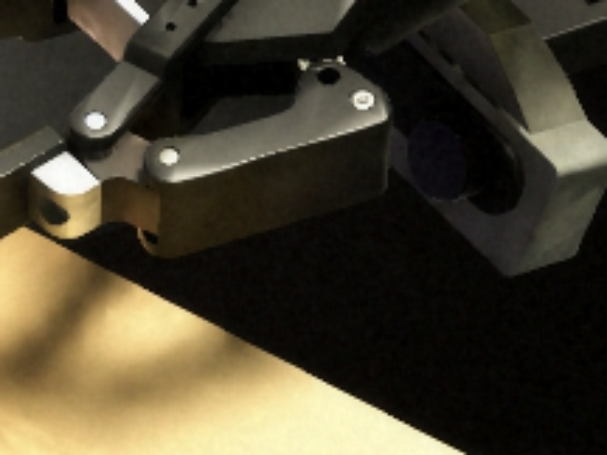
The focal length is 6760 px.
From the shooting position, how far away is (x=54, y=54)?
6.013 ft

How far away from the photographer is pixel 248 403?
1.549 metres

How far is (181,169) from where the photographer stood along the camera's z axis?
1.507 metres

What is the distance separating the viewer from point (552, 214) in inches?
63.91

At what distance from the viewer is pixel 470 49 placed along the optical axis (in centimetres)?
162.4

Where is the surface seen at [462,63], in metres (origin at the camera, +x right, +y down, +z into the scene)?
(0.038, -0.040, 1.631)

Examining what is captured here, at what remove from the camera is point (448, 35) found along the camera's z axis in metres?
1.630

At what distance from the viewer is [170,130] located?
1.542 meters

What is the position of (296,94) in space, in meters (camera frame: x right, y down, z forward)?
(-0.002, -0.030, 1.523)

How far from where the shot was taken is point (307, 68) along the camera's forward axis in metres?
1.528

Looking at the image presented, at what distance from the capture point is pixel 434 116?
162.7 centimetres
